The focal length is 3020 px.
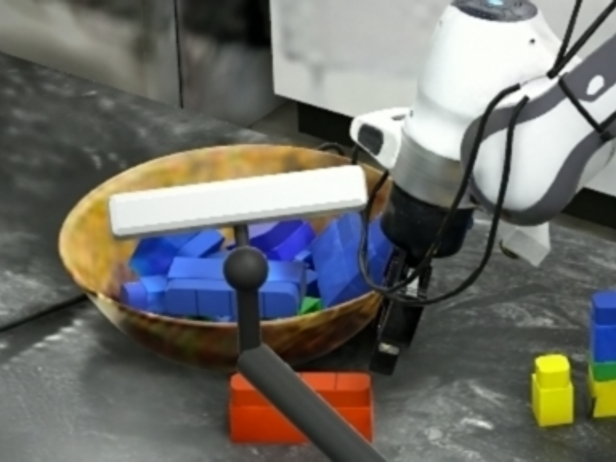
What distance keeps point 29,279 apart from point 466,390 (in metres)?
0.477

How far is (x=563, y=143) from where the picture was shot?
237.8cm

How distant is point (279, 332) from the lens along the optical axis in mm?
2723

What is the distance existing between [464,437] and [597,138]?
42.5cm

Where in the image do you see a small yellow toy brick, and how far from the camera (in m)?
[546, 409], 2.701 m

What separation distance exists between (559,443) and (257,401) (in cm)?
27.1

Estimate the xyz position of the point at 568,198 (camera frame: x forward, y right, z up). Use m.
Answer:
(2.403, 0.208, 0.026)

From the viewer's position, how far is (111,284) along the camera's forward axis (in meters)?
2.899

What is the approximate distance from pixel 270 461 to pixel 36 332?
32.5 centimetres

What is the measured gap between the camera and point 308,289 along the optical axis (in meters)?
2.879

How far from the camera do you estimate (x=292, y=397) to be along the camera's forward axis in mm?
2035

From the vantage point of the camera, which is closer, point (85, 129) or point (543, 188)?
point (543, 188)

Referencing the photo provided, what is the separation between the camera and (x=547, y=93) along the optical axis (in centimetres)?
237.8

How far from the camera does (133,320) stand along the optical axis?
2.748 meters

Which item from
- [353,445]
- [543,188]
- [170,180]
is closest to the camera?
[353,445]

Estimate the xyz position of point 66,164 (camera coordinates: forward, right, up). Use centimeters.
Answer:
(318.1, -25.4, 7.0)

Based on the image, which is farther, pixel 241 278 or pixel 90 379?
pixel 90 379

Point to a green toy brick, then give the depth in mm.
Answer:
[599,368], 2693 mm

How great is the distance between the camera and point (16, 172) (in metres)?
3.169
